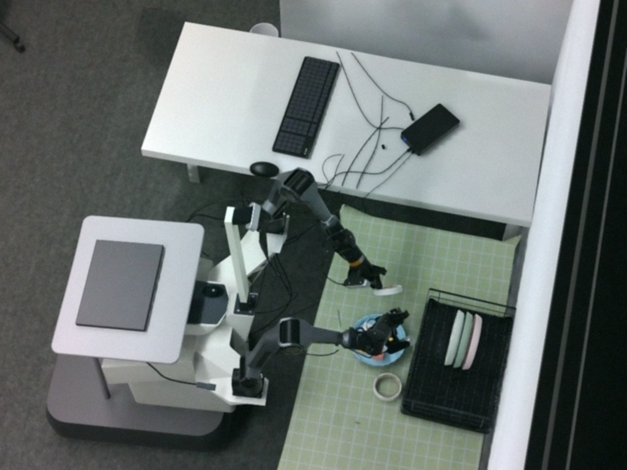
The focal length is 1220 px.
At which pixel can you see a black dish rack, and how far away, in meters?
(457,393), 3.924 meters

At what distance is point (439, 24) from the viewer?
4.748 metres

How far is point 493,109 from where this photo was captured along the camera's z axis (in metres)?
4.430

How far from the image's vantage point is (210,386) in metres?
3.879

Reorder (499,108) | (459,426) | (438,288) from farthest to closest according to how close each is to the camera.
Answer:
1. (499,108)
2. (438,288)
3. (459,426)

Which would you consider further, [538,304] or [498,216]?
[498,216]

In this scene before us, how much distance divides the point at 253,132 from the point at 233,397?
1.022 m

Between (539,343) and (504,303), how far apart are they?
142.1cm

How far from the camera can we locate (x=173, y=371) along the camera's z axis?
13.415 feet

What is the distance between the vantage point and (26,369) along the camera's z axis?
4.774 m

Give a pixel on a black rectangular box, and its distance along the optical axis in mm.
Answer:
(437,122), 4365 mm

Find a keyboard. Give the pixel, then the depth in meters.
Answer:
(307,126), 4.375 meters

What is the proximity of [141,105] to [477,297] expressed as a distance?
1999 mm

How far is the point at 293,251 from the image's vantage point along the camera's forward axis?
5.012 metres

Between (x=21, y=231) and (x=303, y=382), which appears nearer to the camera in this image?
(x=303, y=382)

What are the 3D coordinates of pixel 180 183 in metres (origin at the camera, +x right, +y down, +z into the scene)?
(-0.567, -0.220, 5.183)

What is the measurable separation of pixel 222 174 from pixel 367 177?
1.085 m

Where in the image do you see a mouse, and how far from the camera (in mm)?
[260, 167], 4269 mm

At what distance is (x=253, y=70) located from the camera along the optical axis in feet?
14.847

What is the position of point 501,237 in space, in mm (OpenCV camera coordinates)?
(776, 9, 5030)

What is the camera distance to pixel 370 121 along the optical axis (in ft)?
14.456
